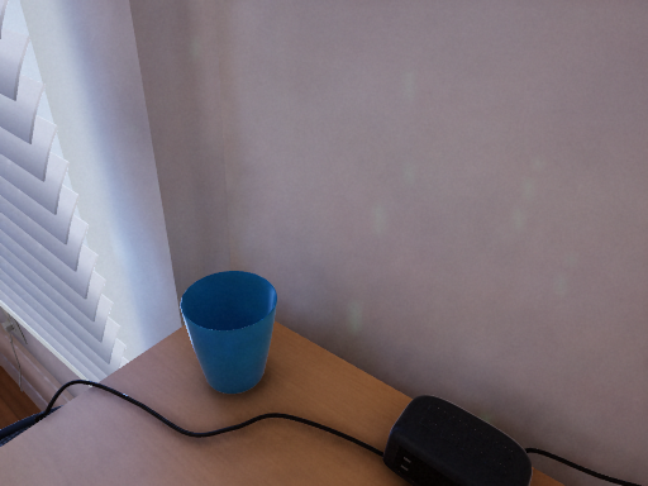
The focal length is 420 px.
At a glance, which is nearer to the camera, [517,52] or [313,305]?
[517,52]

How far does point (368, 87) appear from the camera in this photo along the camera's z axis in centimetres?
31.9

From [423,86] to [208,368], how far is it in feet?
0.891

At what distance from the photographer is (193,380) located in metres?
0.373

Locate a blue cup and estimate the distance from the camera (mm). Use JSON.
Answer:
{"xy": [220, 303], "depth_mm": 380}

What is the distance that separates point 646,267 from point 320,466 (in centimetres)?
25.6

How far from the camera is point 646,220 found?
248 mm

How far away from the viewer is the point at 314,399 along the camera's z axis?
36.4cm

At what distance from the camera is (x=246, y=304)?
384 mm

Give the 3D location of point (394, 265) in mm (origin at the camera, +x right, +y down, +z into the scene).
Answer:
(62, 20, 373)

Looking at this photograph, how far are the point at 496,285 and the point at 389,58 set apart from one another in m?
0.186

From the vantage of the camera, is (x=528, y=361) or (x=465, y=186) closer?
(x=465, y=186)

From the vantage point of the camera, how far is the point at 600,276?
0.902ft

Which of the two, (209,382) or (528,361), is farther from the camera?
(209,382)

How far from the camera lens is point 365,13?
298 millimetres

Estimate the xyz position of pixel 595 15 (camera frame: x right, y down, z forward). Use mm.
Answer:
(145, -121, 224)

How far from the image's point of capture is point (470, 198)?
1.005 feet

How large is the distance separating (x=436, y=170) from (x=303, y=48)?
0.146 metres
